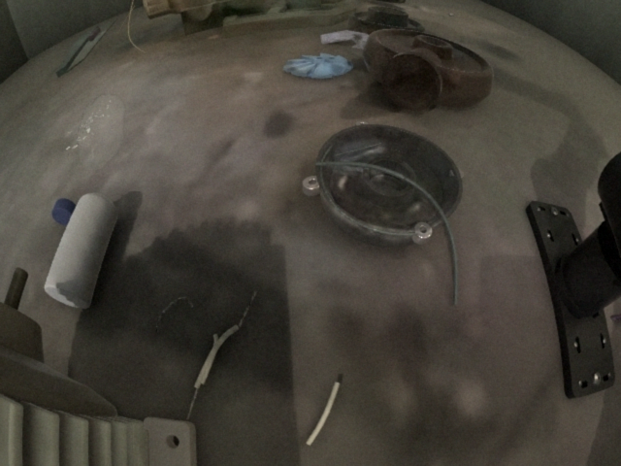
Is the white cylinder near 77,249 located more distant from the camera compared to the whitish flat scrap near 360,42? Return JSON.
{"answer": false}
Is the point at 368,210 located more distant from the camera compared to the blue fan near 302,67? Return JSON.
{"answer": false}
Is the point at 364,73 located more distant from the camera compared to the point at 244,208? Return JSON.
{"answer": true}
